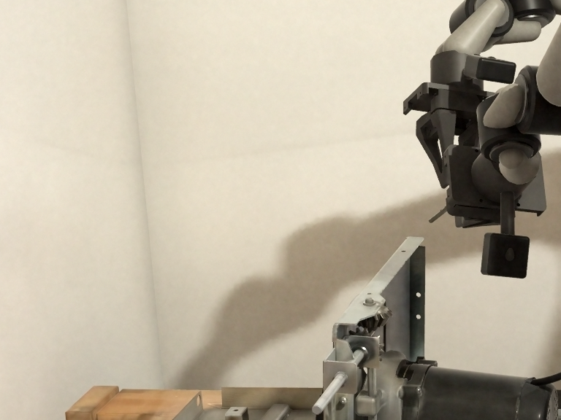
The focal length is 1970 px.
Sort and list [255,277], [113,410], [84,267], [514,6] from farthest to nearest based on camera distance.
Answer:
[255,277], [84,267], [113,410], [514,6]

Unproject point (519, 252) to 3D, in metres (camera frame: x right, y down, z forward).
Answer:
(0.234, 0.042, 1.932)

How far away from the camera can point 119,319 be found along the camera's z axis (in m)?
2.751

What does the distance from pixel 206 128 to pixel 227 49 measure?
0.121 metres

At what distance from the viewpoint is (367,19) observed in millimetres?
2693

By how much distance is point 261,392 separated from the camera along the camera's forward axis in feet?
7.500

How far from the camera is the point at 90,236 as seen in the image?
8.698 ft

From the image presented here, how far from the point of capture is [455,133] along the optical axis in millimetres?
2128

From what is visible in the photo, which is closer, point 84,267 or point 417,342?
point 417,342

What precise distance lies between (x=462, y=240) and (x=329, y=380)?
3.240 feet

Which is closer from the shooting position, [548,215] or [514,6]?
[514,6]

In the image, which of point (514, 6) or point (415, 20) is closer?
point (514, 6)

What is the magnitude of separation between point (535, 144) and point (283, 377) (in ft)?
3.519

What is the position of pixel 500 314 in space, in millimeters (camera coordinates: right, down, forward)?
(307, 146, 2754)

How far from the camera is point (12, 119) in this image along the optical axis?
2.408 m

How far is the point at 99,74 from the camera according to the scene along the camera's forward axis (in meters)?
2.682

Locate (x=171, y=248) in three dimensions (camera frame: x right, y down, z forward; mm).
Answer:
(-158, 56, 2861)

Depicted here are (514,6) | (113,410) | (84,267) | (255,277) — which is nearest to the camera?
(514,6)

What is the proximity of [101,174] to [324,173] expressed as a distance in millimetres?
316

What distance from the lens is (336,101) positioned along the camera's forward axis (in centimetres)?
273.6

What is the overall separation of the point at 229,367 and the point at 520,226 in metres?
0.487

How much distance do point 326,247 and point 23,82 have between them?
56.5 cm

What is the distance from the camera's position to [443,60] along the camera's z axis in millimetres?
2097
